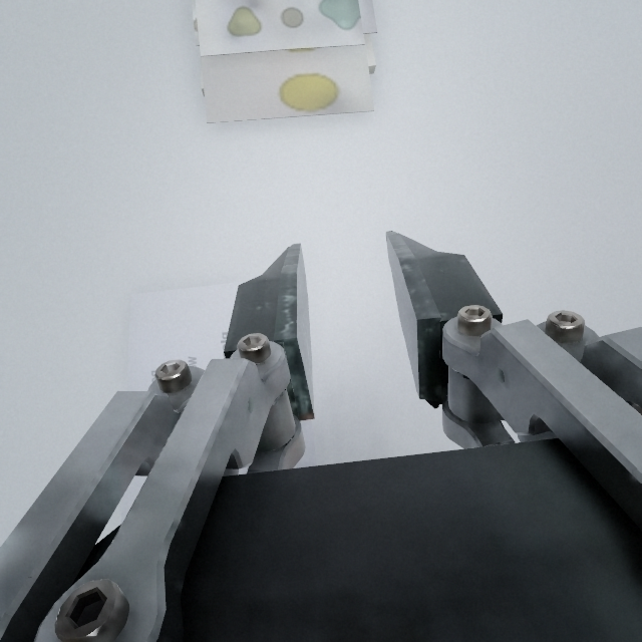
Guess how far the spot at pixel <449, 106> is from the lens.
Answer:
It's about 21.7 centimeters away.
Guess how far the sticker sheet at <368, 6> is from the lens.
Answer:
It's about 20.9 centimeters away.
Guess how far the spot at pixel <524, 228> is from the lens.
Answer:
It's about 21.1 centimeters away.
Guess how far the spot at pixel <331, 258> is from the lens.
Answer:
It's about 20.4 centimeters away.
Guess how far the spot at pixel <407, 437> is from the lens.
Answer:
It's about 19.5 centimeters away.
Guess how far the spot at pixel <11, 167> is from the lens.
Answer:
It's about 20.1 centimeters away.
